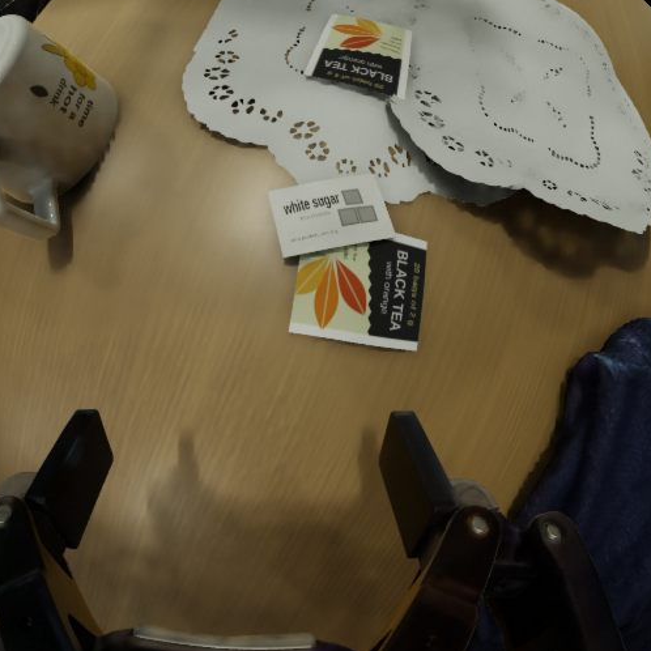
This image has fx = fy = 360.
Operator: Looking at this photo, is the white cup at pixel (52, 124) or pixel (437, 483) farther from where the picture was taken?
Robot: the white cup at pixel (52, 124)
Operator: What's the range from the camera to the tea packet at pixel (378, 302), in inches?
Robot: roughly 6.8 in
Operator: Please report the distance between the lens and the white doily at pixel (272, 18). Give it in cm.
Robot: roughly 16.9 cm
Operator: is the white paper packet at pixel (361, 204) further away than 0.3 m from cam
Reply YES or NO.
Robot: NO
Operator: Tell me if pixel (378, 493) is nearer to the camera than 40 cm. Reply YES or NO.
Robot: YES
